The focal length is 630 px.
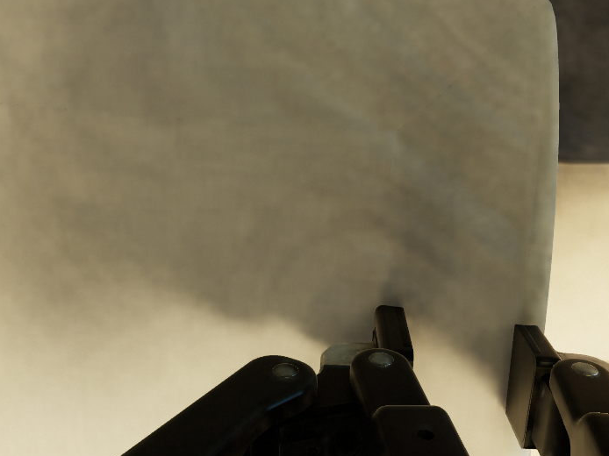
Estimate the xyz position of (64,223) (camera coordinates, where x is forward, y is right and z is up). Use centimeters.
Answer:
(16.0, -5.9, 0.1)

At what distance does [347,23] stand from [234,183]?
0.05 m

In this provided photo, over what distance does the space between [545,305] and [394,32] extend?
73 mm

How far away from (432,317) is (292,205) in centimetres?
4.3

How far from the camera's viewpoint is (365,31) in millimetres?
140

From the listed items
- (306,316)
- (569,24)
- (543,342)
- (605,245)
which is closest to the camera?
(543,342)

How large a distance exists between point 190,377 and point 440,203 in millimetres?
80

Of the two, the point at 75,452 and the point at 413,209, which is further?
the point at 75,452

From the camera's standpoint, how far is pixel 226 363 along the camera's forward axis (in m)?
0.17

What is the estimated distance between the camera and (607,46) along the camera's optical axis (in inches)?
7.02

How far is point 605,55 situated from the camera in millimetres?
179

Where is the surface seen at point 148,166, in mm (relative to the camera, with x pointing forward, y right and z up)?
(152, -37, 15)

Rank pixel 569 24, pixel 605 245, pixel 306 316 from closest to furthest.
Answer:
pixel 306 316 < pixel 569 24 < pixel 605 245

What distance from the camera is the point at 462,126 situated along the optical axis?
0.14 m

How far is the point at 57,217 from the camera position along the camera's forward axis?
159 mm

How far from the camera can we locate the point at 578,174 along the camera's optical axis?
0.616 feet

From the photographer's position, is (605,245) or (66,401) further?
(605,245)

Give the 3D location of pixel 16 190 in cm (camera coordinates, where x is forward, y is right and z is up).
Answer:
(15.9, -7.1, 0.9)

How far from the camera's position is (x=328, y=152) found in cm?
14.6

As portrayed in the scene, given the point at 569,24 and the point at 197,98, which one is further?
the point at 569,24

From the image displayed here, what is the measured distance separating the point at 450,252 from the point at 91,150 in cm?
8.9

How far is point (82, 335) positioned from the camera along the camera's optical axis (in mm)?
168
